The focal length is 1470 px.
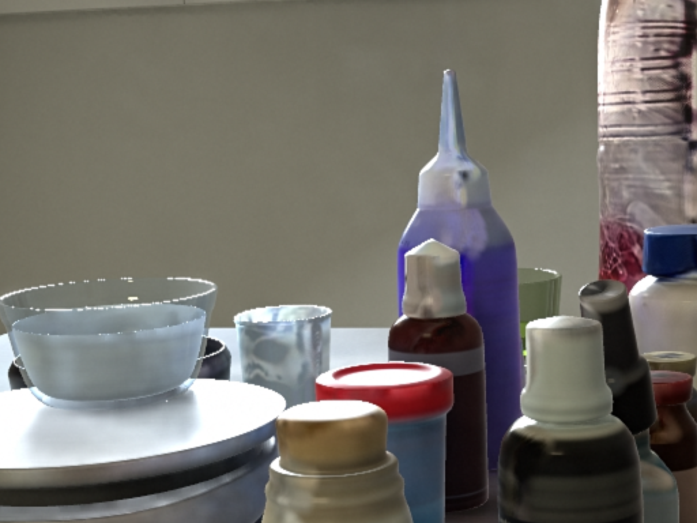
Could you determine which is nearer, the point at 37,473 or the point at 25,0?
the point at 37,473

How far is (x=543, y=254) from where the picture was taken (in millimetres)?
2204

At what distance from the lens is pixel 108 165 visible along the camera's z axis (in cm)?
235.7

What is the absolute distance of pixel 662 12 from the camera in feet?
2.082

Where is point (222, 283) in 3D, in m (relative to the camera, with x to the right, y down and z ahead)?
(-0.199, 0.036, 2.335)

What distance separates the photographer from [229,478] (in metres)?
0.494

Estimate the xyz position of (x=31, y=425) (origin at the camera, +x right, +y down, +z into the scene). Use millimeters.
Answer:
(-111, 58, 521)

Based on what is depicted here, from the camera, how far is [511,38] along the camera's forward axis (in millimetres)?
2175

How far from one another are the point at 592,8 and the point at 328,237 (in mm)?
531

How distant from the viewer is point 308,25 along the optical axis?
224.7 cm

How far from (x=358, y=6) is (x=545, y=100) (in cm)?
31.7

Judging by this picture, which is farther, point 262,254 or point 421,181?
point 262,254

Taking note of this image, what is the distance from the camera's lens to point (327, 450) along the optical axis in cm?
39.6

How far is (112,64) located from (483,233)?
72.58 inches

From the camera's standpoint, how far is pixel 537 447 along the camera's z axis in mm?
351

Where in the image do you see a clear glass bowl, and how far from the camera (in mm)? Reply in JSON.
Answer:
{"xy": [90, 328], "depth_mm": 524}

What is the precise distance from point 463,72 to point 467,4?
101mm

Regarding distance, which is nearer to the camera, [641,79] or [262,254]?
[641,79]
